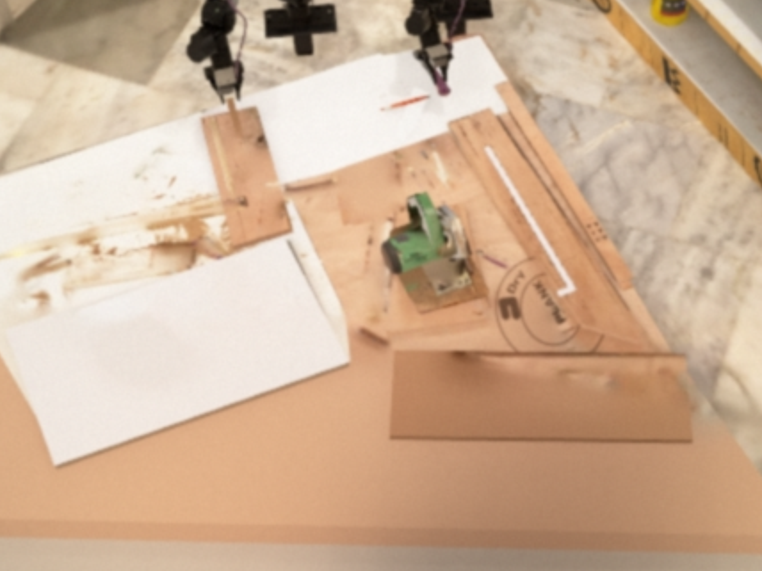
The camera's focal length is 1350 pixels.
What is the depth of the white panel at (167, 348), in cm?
327.0
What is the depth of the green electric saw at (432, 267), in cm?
352.2
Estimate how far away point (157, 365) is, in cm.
331.2
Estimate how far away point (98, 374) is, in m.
3.300
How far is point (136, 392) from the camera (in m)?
3.270
